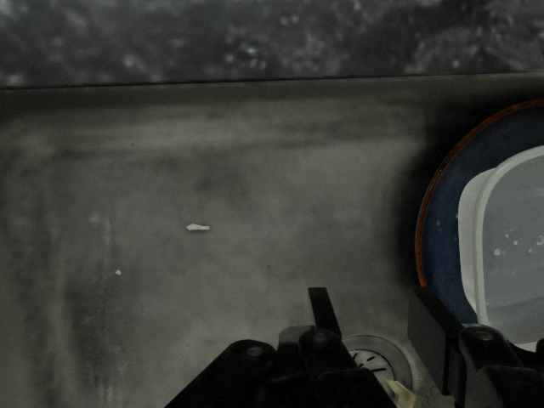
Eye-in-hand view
**How far do I shift left or right to line up with point (394,116), in cm? No need to be exact.**
right 6 cm

**How far do I shift left or right to line up with point (181,160), in cm? No need to be exact.**
left 10 cm

**How far do I shift left or right to line up with point (145,280), in cm? No need to be exact.**
left 13 cm

